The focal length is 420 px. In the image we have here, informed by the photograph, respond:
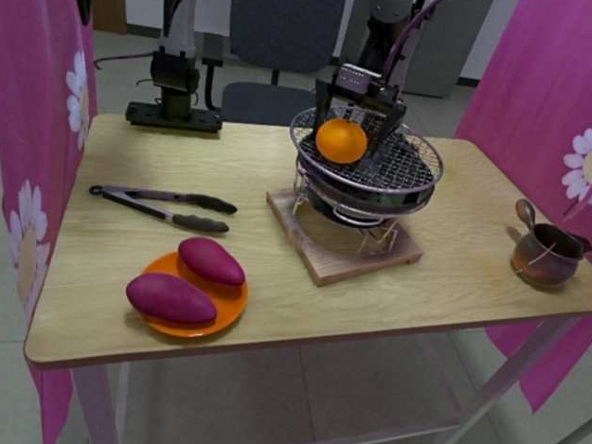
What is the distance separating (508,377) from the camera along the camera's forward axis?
0.987 m

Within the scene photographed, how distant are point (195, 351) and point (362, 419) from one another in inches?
36.06

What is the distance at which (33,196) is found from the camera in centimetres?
51.1

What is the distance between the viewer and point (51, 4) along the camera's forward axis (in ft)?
2.025

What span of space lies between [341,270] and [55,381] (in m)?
0.513

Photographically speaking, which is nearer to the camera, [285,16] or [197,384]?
[197,384]

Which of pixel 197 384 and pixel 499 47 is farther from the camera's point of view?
pixel 197 384

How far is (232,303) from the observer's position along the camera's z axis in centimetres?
60.0

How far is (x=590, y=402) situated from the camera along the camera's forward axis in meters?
1.491

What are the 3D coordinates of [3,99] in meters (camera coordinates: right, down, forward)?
(-0.283, -0.119, 0.408)

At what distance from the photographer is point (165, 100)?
0.865 meters

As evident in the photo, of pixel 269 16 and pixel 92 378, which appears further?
pixel 269 16

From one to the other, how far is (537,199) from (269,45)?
1223 millimetres

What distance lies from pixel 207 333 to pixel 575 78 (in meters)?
0.916

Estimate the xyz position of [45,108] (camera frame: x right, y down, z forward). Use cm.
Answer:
(-31.6, -14.4, 53.1)

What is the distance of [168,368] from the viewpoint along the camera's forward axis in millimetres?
1298

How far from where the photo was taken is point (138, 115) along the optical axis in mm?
880

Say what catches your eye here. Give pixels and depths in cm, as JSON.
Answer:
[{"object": "wooden base board", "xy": [326, 275], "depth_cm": 65.5}, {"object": "grill rack", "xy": [296, 117], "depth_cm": 69.9}, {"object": "round metal bowl", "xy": [372, 214], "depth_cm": 61.0}, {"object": "brown teapot", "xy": [556, 274], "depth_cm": 72.8}, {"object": "purple sweet potato", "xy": [186, 301], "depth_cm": 53.8}, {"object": "orange", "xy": [331, 141], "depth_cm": 58.8}]
